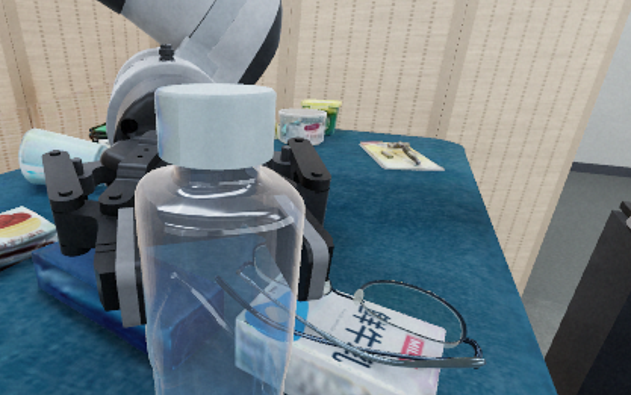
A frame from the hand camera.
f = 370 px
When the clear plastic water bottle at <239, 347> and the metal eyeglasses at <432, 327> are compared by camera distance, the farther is the metal eyeglasses.
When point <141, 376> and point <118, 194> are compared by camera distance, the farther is point <141, 376>.
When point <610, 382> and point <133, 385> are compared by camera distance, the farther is point <610, 382>.
